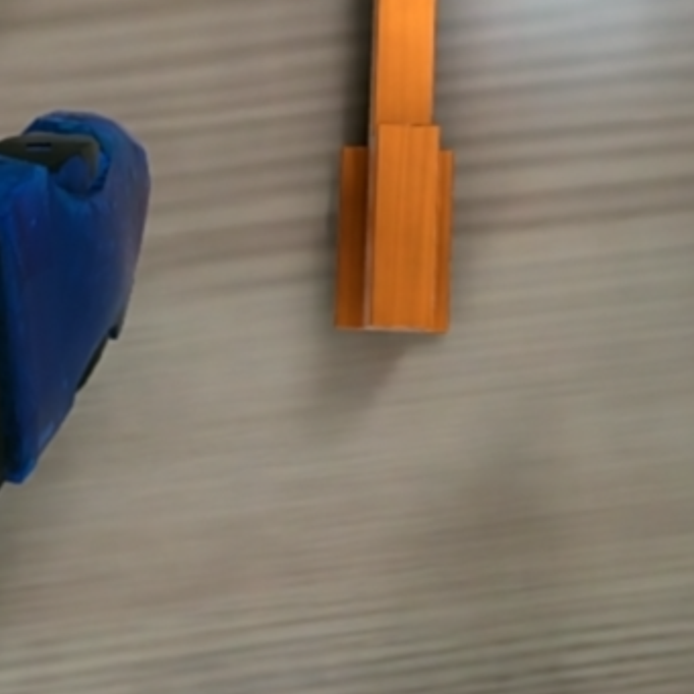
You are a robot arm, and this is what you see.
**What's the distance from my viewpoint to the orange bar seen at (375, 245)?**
154 millimeters

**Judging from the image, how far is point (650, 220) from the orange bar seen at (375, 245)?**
47 millimeters

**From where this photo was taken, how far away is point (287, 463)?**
176 millimeters

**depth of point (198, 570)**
176 millimeters

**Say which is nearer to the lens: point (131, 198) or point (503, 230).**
point (131, 198)

